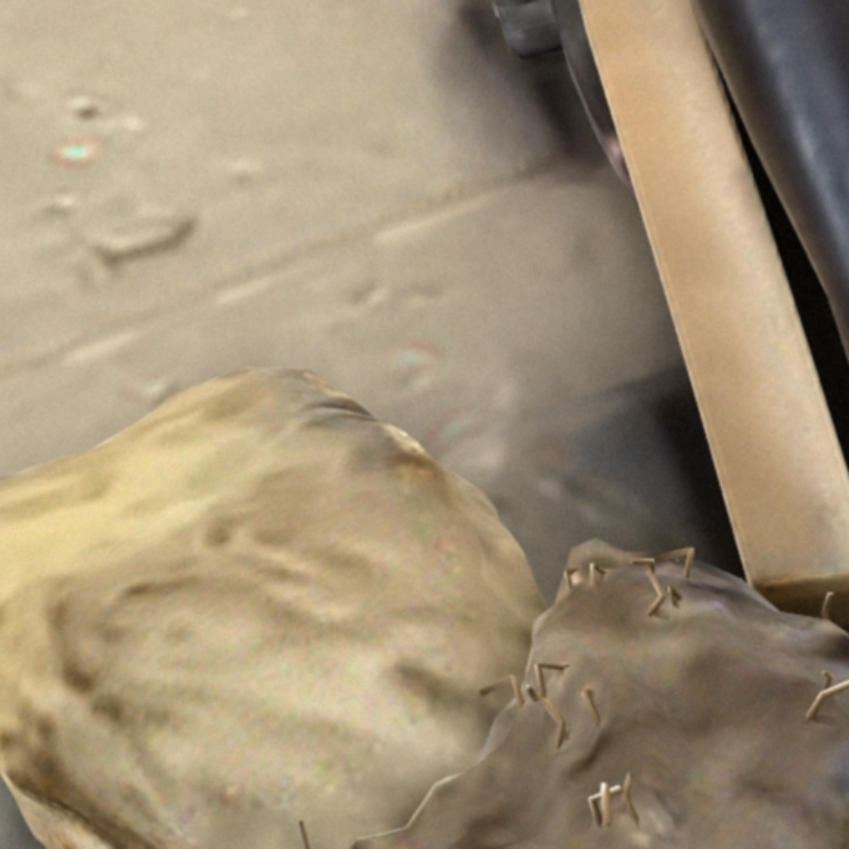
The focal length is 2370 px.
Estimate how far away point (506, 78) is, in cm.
35.9
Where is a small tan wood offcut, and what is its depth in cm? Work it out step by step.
Location: (774, 519)
Edges: (675, 325), (791, 291)
Size in the image = √((791 - 675)² + (325 - 291)²) = 121 px
Real size ≈ 1.5 cm
Depth = focal length × real size / size in the image = 2370 × 1.5 / 121 = 29.4 cm
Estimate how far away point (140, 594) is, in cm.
26.8
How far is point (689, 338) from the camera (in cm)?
29.6
